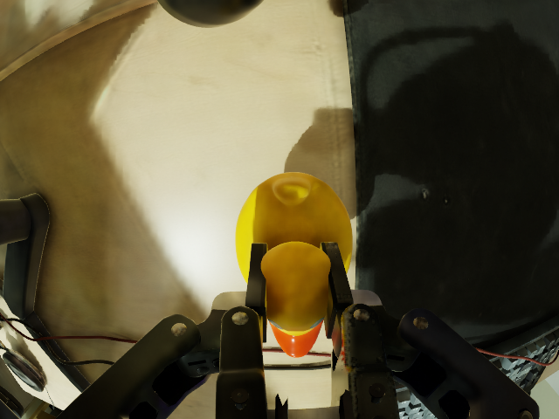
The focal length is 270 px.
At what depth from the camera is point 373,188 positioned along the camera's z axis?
19.2 cm

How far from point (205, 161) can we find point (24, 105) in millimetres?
230

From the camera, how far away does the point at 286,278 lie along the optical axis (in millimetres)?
92

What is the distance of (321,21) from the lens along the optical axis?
16.5cm

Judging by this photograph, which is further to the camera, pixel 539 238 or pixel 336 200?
pixel 539 238

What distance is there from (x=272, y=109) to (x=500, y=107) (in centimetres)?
20.0

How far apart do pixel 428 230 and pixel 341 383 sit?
6.85 inches

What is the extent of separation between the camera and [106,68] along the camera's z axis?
17.5cm

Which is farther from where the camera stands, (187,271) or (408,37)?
(187,271)

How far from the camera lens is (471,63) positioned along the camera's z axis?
0.16m

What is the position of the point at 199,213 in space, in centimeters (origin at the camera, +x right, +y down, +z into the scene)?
(-6.2, 0.3, 20.3)

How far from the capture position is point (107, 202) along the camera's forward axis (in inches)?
8.02

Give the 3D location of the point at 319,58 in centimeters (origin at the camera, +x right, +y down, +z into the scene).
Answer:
(2.9, -10.9, 17.3)

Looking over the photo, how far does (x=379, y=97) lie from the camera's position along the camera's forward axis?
175 millimetres

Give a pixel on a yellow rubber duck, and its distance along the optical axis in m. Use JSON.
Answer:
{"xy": [298, 210], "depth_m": 0.122}

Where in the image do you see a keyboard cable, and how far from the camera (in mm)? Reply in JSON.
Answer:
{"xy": [101, 360], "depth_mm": 221}

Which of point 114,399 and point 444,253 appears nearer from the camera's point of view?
point 114,399

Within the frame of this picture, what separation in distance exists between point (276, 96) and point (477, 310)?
0.933ft

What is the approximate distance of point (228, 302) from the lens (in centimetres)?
9.0
